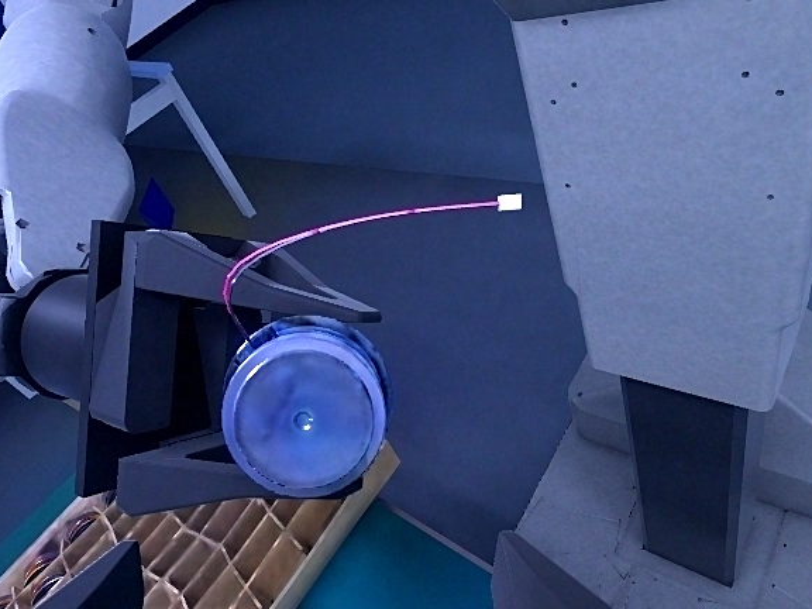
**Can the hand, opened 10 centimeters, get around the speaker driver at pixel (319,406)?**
yes

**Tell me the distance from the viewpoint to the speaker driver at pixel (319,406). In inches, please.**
6.2 inches

